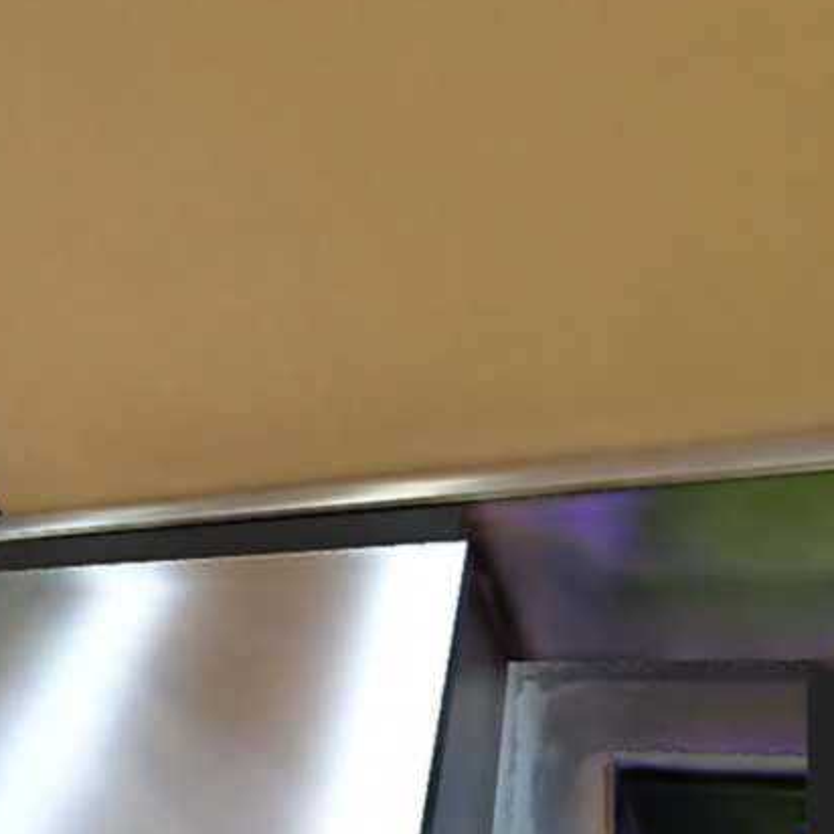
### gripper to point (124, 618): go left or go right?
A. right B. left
B

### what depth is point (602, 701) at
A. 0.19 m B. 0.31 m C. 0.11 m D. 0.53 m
B

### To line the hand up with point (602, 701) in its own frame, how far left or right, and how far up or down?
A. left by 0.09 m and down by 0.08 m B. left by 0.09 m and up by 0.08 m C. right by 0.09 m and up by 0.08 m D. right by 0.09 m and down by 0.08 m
D

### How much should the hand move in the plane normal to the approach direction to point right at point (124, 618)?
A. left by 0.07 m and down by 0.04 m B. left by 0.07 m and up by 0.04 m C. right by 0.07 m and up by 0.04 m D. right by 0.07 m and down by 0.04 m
A

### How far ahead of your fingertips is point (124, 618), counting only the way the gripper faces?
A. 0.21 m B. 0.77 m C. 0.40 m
A

